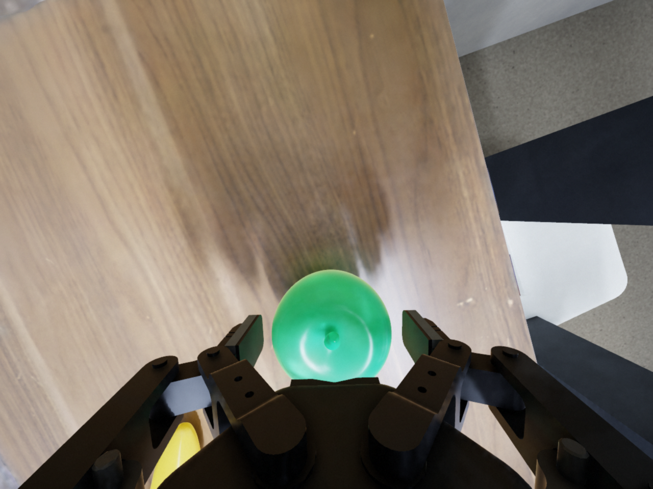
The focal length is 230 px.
Tell me the distance from the viewpoint to the surface at [258, 270]. Give it in inches. Format: JSON
Answer: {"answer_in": 7.3}
Could you estimate how far the green apple near [326, 326] is from the camera? Give it in inches. Format: JSON
Answer: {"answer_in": 4.7}
Between the surface at [413, 5] and the surface at [501, 15], how much farther out is the latter? Give it in inches. Format: JSON
Answer: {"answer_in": 23.7}
Could you work out the distance between the surface at [413, 5] and the green apple near [326, 326]? Give it in inches. Format: JSON
Answer: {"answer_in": 8.6}
Report the depth value at the surface at [32, 397]. Give it in inches. Format: JSON
Answer: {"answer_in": 7.9}
How distant is the surface at [258, 270] from the surface at [408, 243]? Give it in inches. Format: JSON
Answer: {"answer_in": 4.7}
Guess how far the surface at [408, 243] is from the lens. Give it in inches. Format: JSON
Answer: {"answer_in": 7.2}
What's the distance to the surface at [1, 241] from the camera position? Give it in inches. Format: JSON
Answer: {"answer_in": 7.3}
